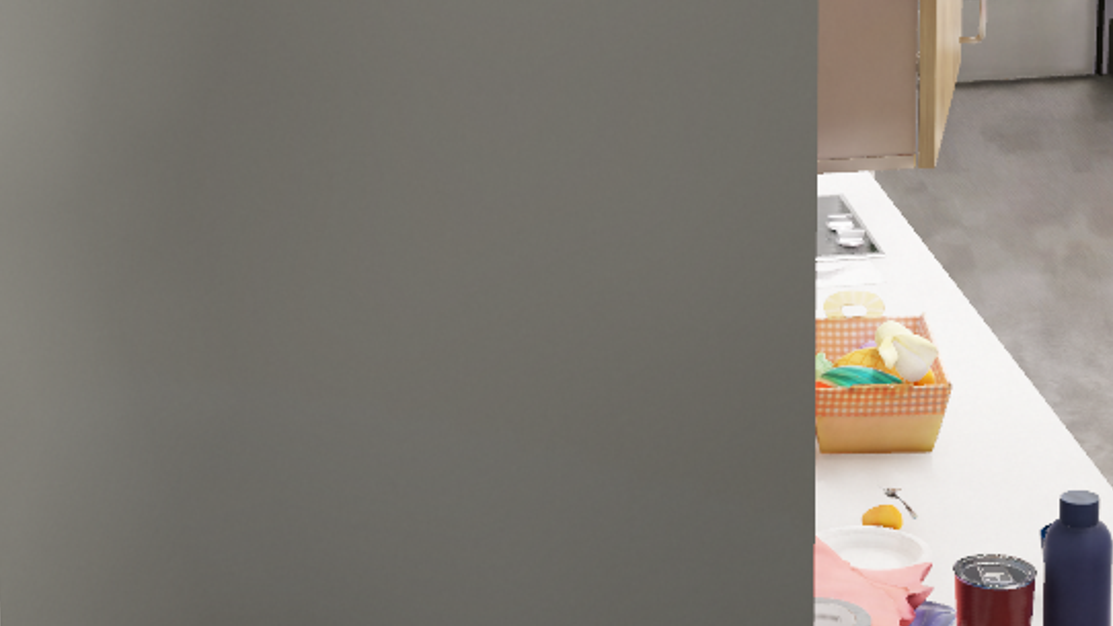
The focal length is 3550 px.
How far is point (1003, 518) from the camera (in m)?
4.315
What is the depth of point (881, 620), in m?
3.918
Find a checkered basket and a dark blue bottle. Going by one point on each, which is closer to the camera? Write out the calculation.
Checkered basket: at (842, 411), depth: about 448.4 cm
Dark blue bottle: at (1075, 583), depth: about 379.2 cm
Depths: 379.2 < 448.4
Closer: dark blue bottle
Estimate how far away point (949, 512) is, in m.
4.336
